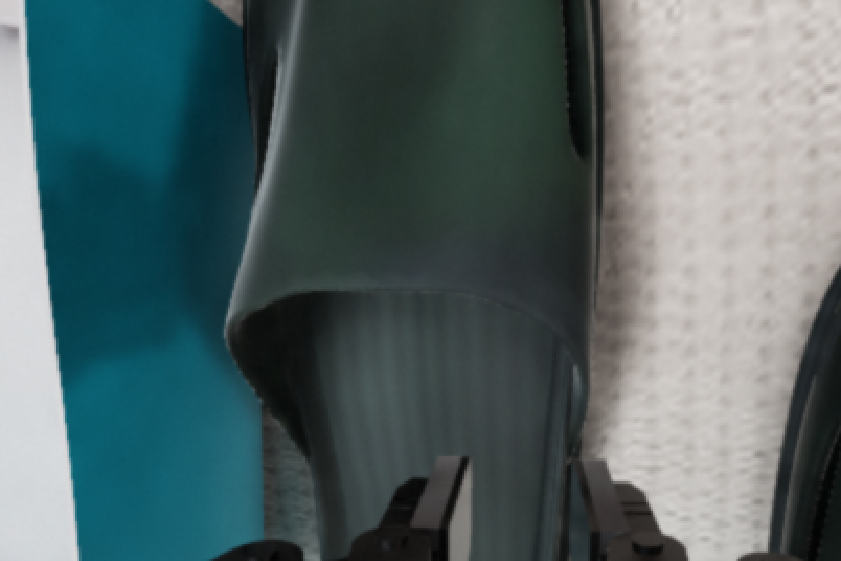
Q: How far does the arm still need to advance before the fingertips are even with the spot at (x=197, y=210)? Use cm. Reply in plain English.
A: The approach-axis offset between the TCP and the spot at (x=197, y=210) is 8.6 cm.
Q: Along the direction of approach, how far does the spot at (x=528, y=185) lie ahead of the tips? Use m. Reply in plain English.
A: The remaining forward travel before the fingers are even with the spot at (x=528, y=185) is 0.044 m.
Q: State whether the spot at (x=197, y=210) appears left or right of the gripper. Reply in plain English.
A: Relative to the end effector, the spot at (x=197, y=210) falls on the left.
